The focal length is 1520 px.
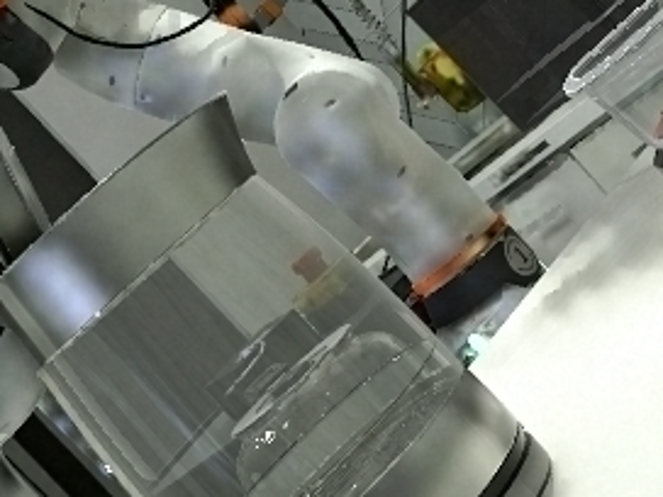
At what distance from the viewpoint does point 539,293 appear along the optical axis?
3.575 feet

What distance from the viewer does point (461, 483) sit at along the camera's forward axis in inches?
25.80

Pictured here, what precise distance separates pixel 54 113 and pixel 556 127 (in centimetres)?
106.8

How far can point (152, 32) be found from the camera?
59.54 inches

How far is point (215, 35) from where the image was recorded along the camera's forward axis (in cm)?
151.9

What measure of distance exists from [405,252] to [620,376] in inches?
30.76

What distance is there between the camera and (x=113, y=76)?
1.521 meters

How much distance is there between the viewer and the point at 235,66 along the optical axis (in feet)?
4.963

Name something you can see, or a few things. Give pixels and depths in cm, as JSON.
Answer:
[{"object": "glass kettle", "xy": [305, 478], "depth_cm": 64.5}]

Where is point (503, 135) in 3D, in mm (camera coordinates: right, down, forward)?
(317, -210, 2793)

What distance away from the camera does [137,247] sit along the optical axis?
649 mm

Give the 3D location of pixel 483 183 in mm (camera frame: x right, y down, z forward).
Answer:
(219, -93, 2182)

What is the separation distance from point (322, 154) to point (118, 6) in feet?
0.881

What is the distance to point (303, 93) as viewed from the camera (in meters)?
1.430
